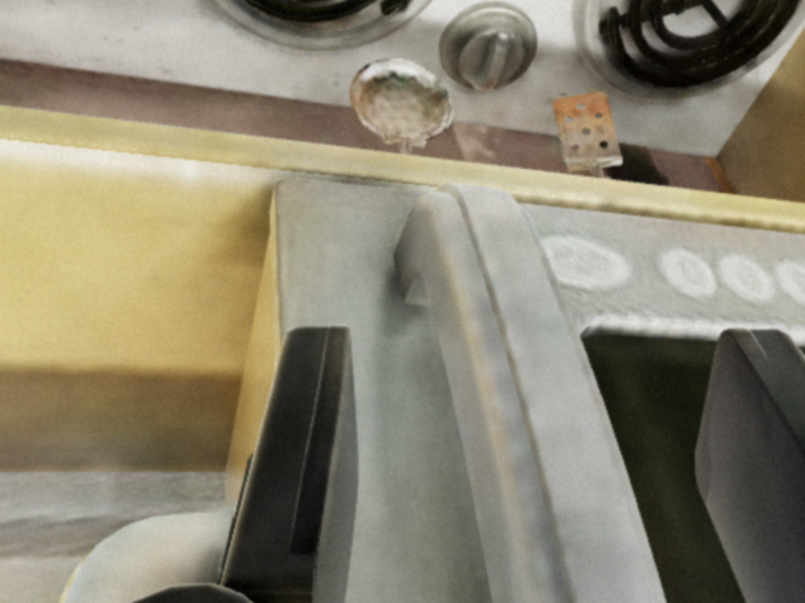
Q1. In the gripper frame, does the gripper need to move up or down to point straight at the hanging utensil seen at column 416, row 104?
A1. It's down.

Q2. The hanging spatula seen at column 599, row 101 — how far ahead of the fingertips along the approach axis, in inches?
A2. 12.9 inches.

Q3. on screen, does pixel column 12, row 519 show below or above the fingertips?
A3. In the image, pixel column 12, row 519 is below the fingertips.

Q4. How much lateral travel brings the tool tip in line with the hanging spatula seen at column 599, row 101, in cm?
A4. Probably 7.4 centimeters to the right.

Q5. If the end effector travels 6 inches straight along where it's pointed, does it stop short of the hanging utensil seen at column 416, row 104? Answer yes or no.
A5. Yes.

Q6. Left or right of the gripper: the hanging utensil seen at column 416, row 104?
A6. Left, that's it.

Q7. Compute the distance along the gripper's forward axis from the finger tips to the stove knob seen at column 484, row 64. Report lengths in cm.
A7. Approximately 36.4 centimeters.

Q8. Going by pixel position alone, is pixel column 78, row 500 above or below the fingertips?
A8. In the image, pixel column 78, row 500 is below the fingertips.

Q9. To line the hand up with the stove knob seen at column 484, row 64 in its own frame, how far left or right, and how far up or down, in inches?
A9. Move the gripper 0.7 inches to the right and 2.0 inches down.

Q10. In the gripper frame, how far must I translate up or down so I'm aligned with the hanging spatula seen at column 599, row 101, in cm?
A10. The TCP, moving up or down in gripper coordinates to center on the hanging spatula seen at column 599, row 101, needs to go 6.0 centimeters down.

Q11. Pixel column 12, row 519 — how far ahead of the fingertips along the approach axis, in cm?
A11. About 10.2 centimeters, forward only.

